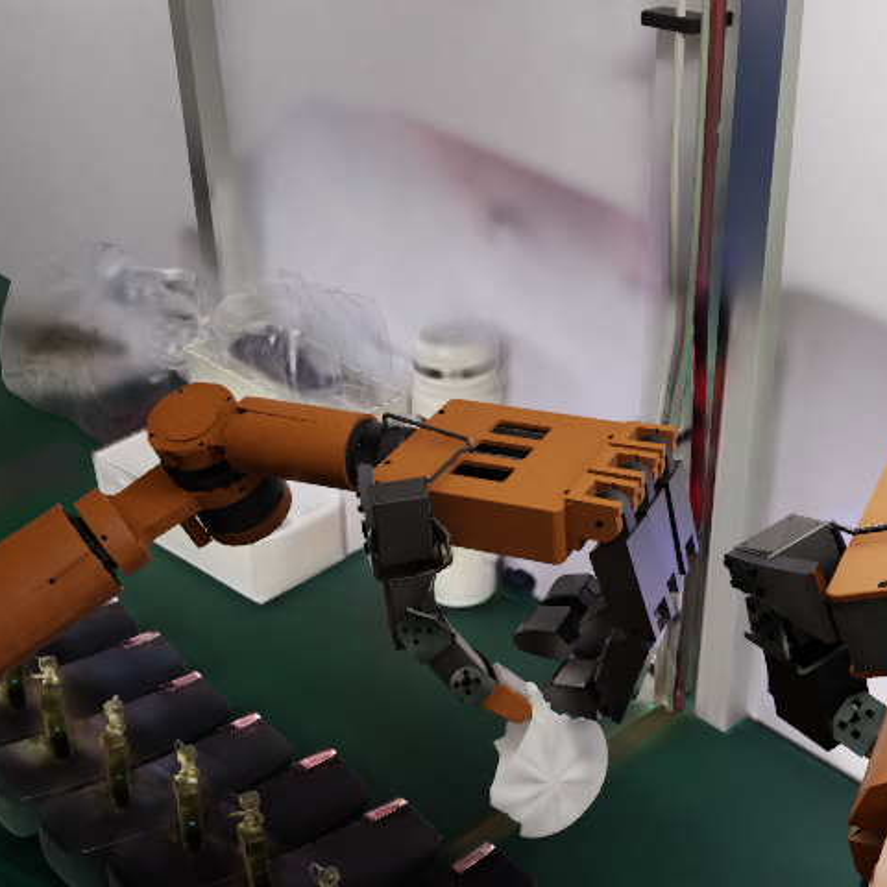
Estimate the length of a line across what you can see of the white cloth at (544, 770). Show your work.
Actual span ~ 7.4 cm
Edges: (517, 822), (572, 717)
Span in pixels = sqrt((572 - 517)**2 + (822 - 717)**2) = 119 px
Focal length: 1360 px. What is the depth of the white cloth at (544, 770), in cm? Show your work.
Depth = focal length * actual span / span in pixels = 1360 * 7.4 / 119 = 84.6 cm
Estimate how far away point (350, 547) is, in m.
1.337
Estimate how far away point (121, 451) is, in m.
1.408
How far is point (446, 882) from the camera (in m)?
0.891
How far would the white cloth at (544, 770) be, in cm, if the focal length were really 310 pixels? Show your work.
Depth = focal length * actual span / span in pixels = 310 * 7.4 / 119 = 19.3 cm
